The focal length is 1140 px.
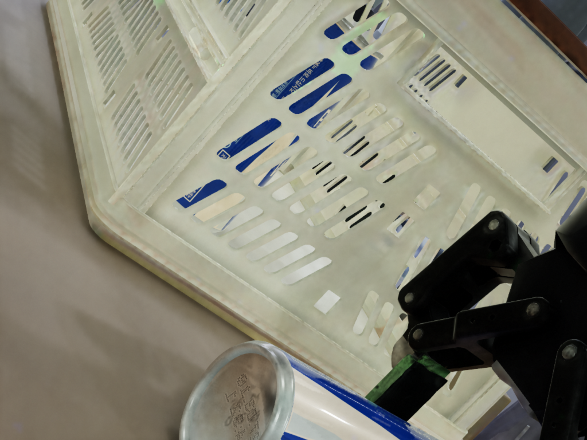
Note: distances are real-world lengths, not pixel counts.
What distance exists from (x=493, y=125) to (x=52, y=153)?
1.038 feet

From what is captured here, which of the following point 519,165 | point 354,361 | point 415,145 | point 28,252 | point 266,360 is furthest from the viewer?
point 519,165

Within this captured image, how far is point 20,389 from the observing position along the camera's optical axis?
0.354 meters

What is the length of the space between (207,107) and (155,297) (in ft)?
0.284

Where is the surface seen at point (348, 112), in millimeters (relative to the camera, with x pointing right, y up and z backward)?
(25, 49, -520)

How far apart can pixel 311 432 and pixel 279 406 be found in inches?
0.60

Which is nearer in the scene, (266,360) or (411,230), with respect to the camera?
(266,360)

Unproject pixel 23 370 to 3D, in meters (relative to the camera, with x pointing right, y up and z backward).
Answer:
(-0.086, -0.048, -0.365)

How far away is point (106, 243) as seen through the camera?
51.6 centimetres

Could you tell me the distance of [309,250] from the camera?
77.9 cm

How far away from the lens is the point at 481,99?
0.781 m

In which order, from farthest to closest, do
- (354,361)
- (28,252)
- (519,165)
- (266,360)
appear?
(519,165) → (354,361) → (28,252) → (266,360)

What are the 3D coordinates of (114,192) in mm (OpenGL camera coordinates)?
(-80, 12, -511)

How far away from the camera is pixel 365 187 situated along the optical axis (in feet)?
1.770

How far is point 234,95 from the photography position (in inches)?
19.67

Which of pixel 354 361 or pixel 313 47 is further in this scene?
pixel 354 361

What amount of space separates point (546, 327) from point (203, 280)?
0.561 feet

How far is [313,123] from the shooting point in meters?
0.613

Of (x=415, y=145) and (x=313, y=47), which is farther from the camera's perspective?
(x=415, y=145)

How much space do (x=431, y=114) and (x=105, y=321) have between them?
18.1cm

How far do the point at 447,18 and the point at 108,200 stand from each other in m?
0.171

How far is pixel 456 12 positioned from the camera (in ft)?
1.645

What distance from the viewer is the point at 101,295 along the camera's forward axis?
46.2 centimetres
